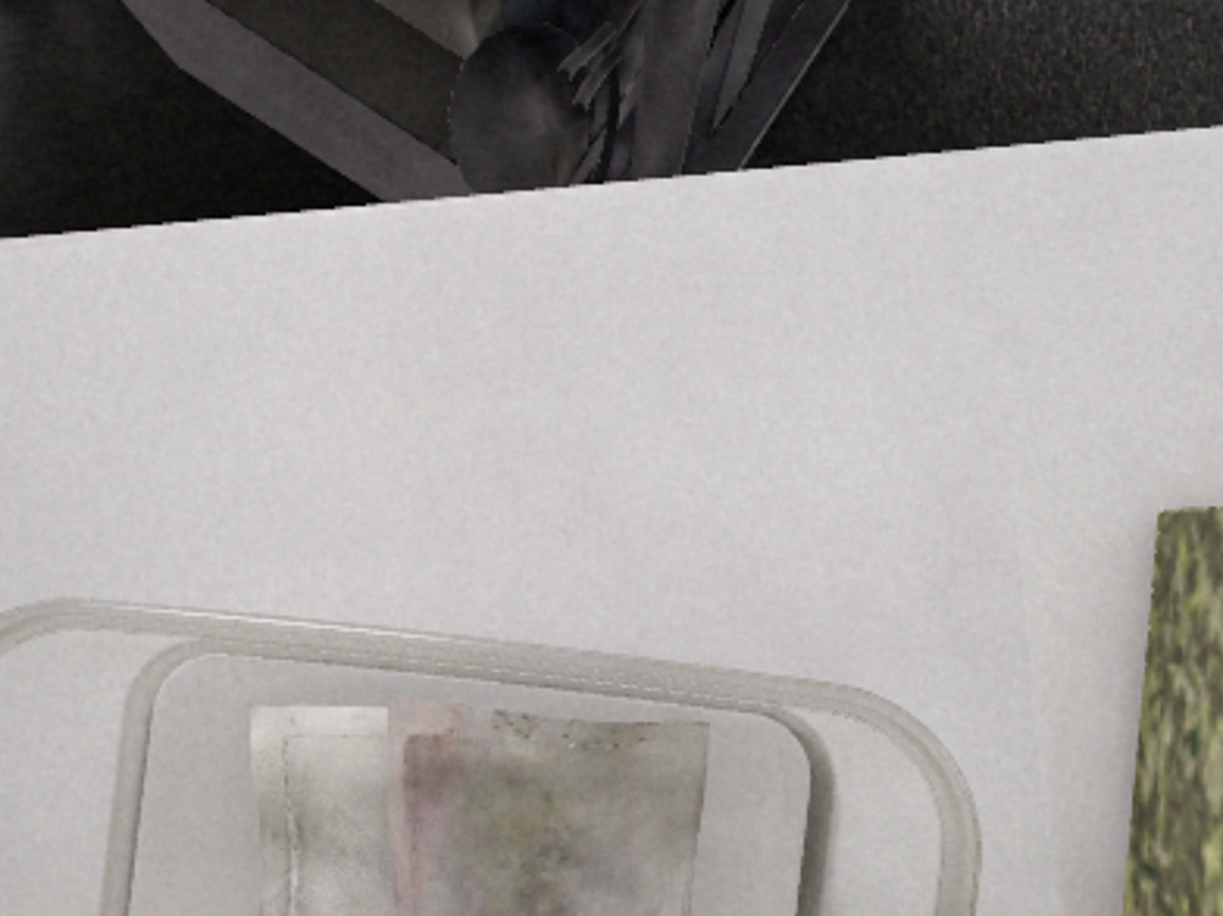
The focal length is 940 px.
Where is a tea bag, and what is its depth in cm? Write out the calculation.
Pixel: (605, 848)
Edge pixels: (394, 872), (691, 898)
Size in pixels = sqrt((691 - 394)^2 + (898 - 872)^2) = 298 px
True size: about 6.0 cm
Depth = focal length * true size / size in pixels = 940 * 6.0 / 298 = 18.9 cm
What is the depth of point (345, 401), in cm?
21.1
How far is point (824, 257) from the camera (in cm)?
21.2
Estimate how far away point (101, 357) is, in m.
0.211
